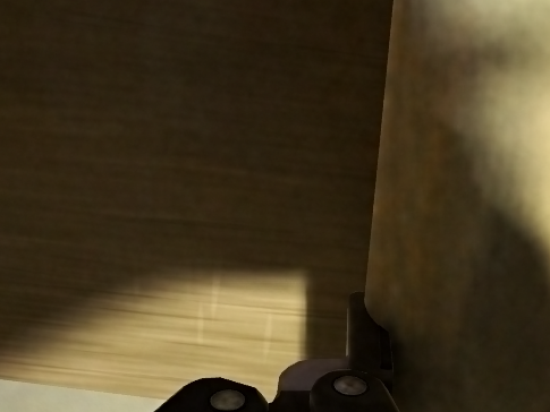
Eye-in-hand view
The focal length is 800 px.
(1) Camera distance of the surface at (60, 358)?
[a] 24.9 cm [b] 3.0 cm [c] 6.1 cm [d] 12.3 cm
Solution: a
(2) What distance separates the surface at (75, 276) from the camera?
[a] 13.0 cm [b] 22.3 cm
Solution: b
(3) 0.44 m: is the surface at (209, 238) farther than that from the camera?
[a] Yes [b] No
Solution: b
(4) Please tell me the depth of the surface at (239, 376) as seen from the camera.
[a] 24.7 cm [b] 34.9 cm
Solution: a
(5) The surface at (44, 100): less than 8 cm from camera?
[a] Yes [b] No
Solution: b
